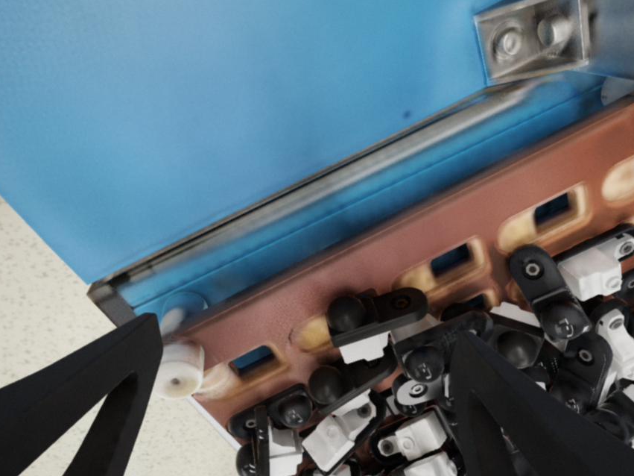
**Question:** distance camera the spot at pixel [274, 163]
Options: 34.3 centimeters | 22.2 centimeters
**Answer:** 22.2 centimeters

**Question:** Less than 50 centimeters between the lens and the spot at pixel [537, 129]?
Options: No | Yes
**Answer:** Yes

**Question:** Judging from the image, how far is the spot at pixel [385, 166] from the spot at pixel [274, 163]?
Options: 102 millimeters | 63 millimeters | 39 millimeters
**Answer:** 63 millimeters

